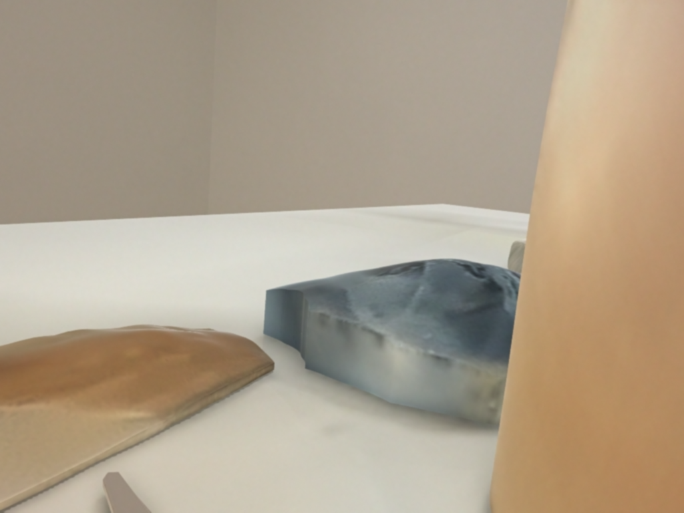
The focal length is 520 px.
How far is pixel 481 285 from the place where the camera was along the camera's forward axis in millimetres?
180

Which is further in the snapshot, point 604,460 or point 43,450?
point 43,450

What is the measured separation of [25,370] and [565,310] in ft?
0.412

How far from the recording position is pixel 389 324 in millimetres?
165

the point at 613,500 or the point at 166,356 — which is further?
the point at 166,356

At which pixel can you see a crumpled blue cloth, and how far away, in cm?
[419, 345], 15.7 cm

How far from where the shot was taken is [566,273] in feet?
0.278

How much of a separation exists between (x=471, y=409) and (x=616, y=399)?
8.2cm

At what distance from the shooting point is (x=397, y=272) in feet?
0.630

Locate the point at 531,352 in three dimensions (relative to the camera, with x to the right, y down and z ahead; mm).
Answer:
(35, 17, 95)

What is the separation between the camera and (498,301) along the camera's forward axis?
0.175 meters

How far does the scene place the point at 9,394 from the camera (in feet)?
0.401

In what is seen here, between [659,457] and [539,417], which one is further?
[539,417]

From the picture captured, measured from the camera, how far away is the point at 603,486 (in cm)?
7.7

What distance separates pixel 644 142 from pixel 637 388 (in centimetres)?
3.3

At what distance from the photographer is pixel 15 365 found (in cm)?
13.3

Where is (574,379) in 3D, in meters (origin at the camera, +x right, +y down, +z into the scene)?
(0.036, 0.019, 0.082)
